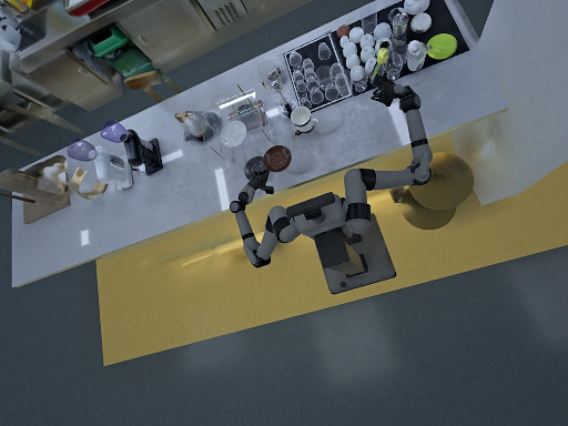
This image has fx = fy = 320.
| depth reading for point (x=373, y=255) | 2.20 m |
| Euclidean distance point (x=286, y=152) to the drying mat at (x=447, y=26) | 1.06 m |
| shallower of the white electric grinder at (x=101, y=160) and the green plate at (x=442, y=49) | The green plate |
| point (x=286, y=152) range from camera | 1.67 m |
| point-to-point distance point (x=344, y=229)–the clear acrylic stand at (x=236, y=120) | 0.78 m |
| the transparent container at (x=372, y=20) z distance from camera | 1.69 m |
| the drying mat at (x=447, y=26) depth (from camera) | 1.65 m |
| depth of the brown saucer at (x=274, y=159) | 1.69 m |
